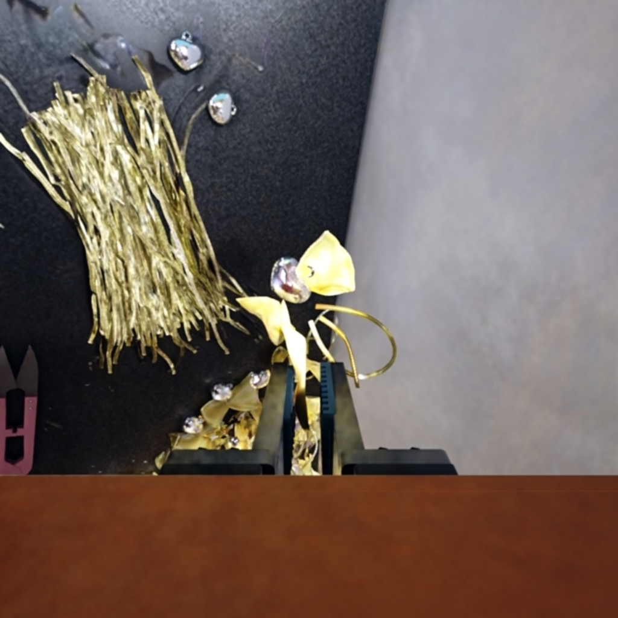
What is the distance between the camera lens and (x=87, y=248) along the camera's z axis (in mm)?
277

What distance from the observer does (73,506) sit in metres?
0.096

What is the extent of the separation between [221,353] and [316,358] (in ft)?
0.259

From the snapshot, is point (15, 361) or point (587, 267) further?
point (15, 361)

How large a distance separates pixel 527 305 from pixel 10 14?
0.264m

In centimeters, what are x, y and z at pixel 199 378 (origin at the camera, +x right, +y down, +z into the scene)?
(-8.0, 5.1, 36.0)

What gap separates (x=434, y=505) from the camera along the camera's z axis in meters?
0.096

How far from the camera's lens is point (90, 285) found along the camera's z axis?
0.295 metres

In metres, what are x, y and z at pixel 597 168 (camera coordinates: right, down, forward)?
(0.105, -0.051, 0.178)

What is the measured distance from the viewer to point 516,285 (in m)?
0.221

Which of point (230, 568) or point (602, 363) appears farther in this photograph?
point (602, 363)

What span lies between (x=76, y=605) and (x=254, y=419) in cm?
32.1

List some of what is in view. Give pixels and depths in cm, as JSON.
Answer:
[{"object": "silver heart charm", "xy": [193, 54], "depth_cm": 24.2}, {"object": "yellow bow", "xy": [288, 279], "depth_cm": 17.7}]

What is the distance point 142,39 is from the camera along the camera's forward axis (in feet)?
0.793

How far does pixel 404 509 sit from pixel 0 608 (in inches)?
2.71

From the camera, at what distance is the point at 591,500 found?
0.097 meters

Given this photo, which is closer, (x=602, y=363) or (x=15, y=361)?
(x=602, y=363)

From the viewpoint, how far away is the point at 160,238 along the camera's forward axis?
0.945 ft
